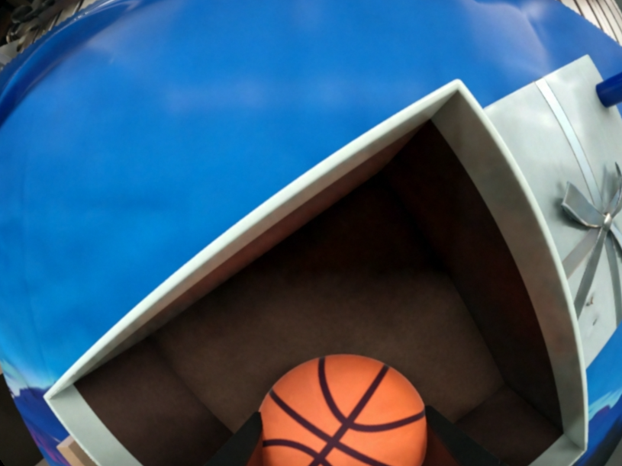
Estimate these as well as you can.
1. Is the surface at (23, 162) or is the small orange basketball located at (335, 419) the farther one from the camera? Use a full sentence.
Given the surface at (23, 162) and the small orange basketball located at (335, 419), the farther one from the lens is the surface at (23, 162).
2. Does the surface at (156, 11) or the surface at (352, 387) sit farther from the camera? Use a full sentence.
When the surface at (156, 11) and the surface at (352, 387) are compared by camera distance, the farther is the surface at (156, 11).
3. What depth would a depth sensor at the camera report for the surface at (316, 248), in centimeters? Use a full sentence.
The distance from the camera to the surface at (316, 248) comes out to 11.1 cm.
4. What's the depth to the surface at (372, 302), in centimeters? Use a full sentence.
The distance between the lens and the surface at (372, 302) is 11.1 cm.
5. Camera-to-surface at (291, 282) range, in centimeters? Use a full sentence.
The range from the camera to the surface at (291, 282) is 11.2 cm.
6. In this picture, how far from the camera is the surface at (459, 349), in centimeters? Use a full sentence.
The image puts the surface at (459, 349) at a depth of 11.0 cm.
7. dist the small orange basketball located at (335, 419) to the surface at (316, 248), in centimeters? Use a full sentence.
As the crow flies, the small orange basketball located at (335, 419) to the surface at (316, 248) is 6.8 cm.
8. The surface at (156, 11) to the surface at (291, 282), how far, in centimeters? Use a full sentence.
The surface at (156, 11) and the surface at (291, 282) are 18.9 cm apart.
